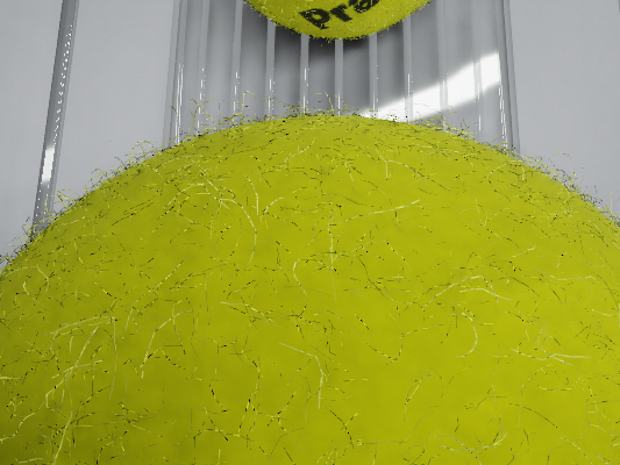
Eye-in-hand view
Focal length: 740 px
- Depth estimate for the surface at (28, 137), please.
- I'd say 200 mm.
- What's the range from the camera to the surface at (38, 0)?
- The surface at (38, 0) sits about 212 mm away.
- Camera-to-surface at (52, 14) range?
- 211 mm from the camera.
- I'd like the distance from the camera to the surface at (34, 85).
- Roughly 205 mm from the viewpoint.
